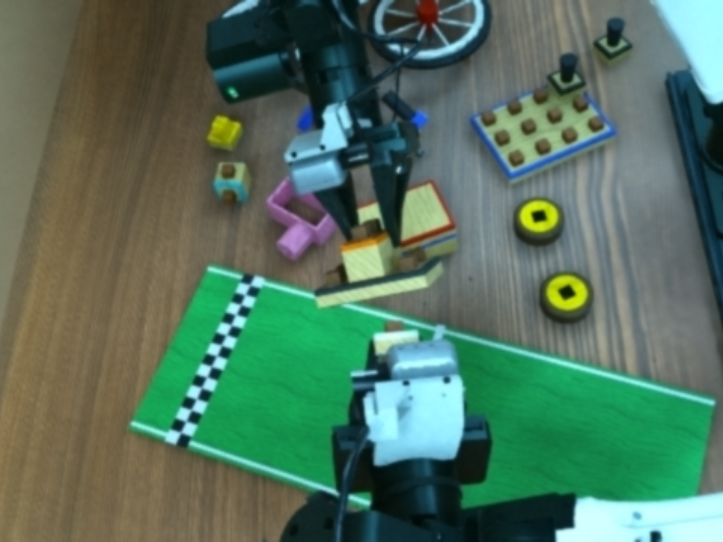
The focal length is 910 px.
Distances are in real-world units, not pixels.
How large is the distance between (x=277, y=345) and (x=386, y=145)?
0.929 ft

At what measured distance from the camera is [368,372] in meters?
0.548

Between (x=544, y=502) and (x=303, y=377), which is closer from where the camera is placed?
(x=544, y=502)

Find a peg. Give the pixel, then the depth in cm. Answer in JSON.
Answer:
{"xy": [610, 42], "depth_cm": 105.4}

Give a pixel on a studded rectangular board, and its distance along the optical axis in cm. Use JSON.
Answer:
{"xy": [543, 145], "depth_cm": 98.7}

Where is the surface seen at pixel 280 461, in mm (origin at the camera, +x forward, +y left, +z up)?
(865, 77, -182)

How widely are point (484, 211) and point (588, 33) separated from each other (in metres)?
0.281

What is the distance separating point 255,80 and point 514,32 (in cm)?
46.9

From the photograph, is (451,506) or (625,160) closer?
(451,506)

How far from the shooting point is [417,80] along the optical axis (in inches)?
43.04

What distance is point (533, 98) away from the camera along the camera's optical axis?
1.032m

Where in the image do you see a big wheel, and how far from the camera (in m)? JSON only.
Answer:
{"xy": [469, 44], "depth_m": 1.055}

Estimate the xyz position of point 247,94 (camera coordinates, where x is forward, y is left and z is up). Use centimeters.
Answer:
(76.7, 9.7, 15.0)

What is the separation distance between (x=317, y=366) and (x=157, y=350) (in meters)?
0.175

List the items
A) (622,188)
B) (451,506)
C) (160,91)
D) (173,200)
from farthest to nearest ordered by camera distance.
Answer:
(160,91), (173,200), (622,188), (451,506)

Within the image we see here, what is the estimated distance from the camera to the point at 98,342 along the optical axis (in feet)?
3.156

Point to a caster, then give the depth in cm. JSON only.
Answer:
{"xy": [556, 309], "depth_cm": 89.4}

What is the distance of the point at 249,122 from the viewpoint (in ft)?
3.587

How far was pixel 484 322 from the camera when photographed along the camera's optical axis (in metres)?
0.919

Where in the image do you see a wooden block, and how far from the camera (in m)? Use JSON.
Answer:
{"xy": [365, 262], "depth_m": 0.731}

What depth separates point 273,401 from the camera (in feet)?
2.945

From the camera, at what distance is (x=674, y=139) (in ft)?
3.293
